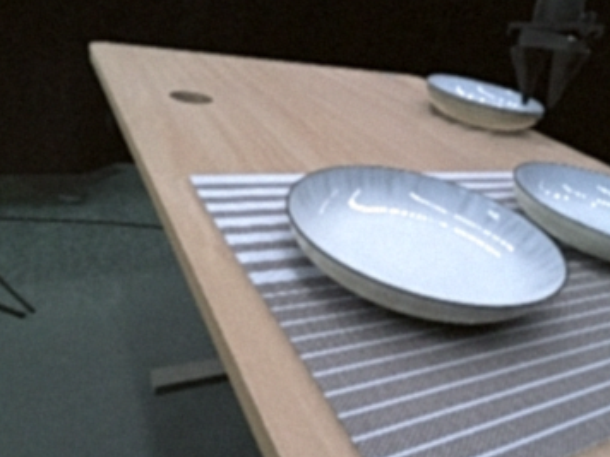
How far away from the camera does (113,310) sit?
1.24m

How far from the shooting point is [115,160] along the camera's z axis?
203.5 centimetres

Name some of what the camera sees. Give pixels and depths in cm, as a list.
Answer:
- white bowl (441, 242): 34.9 cm

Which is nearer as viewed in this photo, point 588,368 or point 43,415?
point 588,368

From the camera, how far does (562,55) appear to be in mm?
645

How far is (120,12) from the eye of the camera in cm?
166.3

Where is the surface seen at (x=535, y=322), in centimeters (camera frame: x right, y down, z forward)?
(14.2, 6.0, 28.9)

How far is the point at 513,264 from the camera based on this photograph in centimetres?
33.0

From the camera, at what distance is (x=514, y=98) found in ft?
2.68

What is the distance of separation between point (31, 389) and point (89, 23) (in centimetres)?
112.9

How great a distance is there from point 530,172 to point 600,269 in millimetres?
139

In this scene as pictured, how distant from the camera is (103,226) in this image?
160.2 centimetres

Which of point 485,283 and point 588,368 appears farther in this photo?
point 485,283

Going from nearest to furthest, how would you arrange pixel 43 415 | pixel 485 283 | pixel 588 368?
pixel 588 368
pixel 485 283
pixel 43 415

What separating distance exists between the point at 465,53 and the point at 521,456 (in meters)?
2.31

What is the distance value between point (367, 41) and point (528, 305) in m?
1.93

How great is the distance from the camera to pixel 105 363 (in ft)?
3.53

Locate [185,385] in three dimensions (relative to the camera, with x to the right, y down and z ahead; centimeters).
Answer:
(-25.8, 35.3, 103.8)
